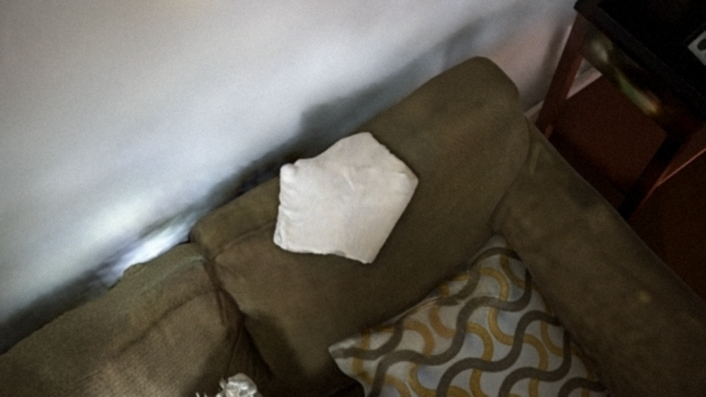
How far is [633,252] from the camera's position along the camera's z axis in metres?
1.497

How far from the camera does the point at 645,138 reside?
7.438 ft

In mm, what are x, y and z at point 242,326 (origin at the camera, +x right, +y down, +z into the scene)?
(-209, 242, 1441)

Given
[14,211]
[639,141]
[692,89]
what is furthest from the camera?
[639,141]

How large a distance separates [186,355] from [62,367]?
206 millimetres

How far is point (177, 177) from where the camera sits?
1421 mm

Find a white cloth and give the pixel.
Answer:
[344,191]

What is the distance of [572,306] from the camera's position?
1530 mm

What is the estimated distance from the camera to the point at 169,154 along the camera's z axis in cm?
135.0

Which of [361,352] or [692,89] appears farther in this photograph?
[692,89]

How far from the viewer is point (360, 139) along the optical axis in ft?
4.818

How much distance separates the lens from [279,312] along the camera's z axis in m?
1.421

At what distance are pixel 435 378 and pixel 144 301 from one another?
56.4 cm

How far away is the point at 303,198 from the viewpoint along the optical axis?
139.6 cm

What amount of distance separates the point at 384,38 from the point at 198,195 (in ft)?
1.579

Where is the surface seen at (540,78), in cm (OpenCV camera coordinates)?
(53.8, -34.3, 218.7)

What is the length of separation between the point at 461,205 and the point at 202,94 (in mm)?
551

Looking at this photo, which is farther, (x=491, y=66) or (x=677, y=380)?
(x=491, y=66)
